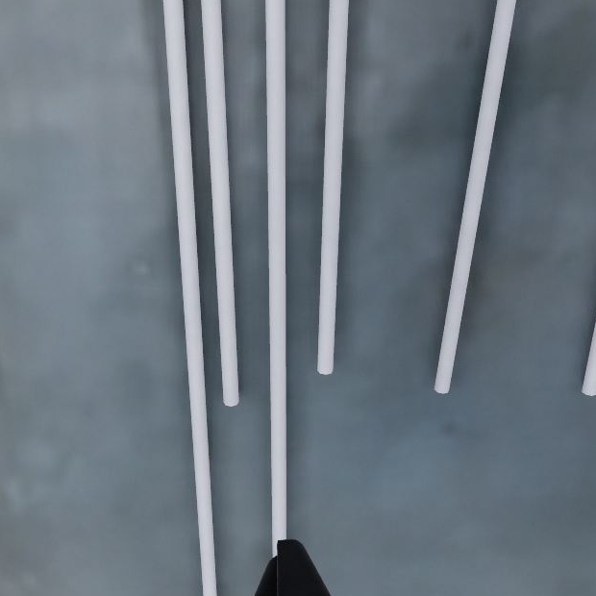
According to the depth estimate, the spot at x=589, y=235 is 5 inches from the camera.
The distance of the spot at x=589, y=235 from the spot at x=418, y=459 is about 2 inches.
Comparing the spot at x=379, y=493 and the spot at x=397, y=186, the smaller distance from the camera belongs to the spot at x=397, y=186.
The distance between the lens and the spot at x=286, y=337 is 5 inches.
